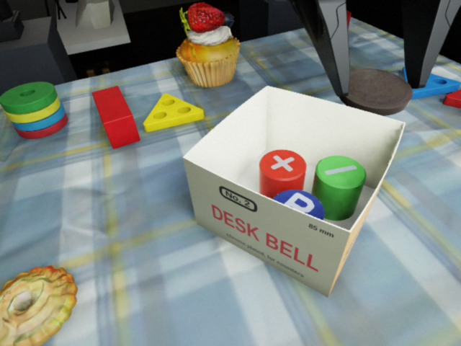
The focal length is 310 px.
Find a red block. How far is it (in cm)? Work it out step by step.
Location: (119, 137)
Edge pixels: (101, 121), (130, 111)
Span in the image = √((130 - 101)² + (121 - 111)²) = 31 px
Actual span ≈ 2.4 cm
Distance from the camera = focal length · actual span / span in the image = 310 · 2.4 / 31 = 24.0 cm
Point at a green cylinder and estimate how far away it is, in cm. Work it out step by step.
Location: (339, 197)
Edge pixels: (325, 218), (346, 156)
Span in the image = √((346 - 325)² + (218 - 156)²) = 65 px
Actual span ≈ 3.9 cm
Distance from the camera = focal length · actual span / span in the image = 310 · 3.9 / 65 = 18.6 cm
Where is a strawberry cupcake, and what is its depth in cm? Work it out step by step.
Location: (215, 58)
Edge pixels: (182, 43), (239, 47)
Span in the image = √((239 - 182)² + (47 - 43)²) = 57 px
Actual span ≈ 5.8 cm
Distance from the camera = focal length · actual span / span in the image = 310 · 5.8 / 57 = 31.5 cm
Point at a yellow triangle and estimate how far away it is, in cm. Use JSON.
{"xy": [181, 114], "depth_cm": 27.6}
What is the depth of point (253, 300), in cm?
15.9
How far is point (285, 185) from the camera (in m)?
0.18
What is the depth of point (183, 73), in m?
0.35
